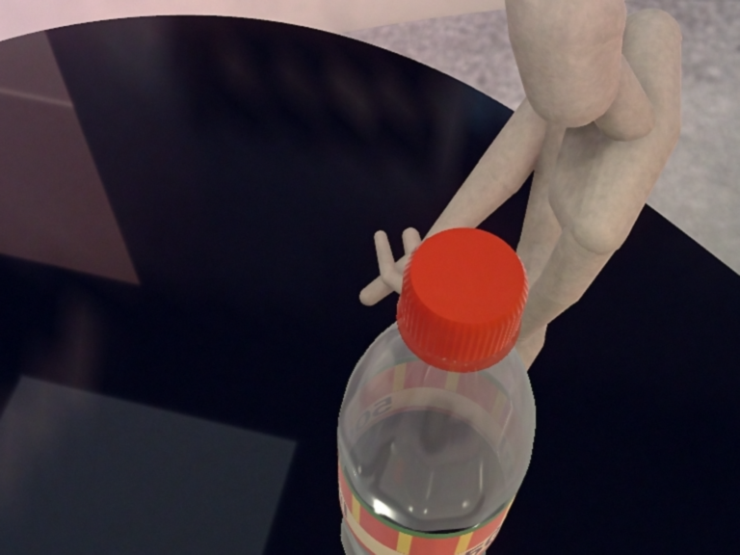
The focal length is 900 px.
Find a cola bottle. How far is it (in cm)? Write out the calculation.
Pixel: (436, 465)
Endpoints: (338, 423), (535, 423)
Apparent span = 535 - 338 = 197 px
Physical span ≈ 6.0 cm
Depth = focal length × physical span / apparent span = 900 × 6.0 / 197 = 27.4 cm
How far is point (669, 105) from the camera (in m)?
0.333
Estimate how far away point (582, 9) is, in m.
0.284
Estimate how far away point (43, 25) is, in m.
1.137
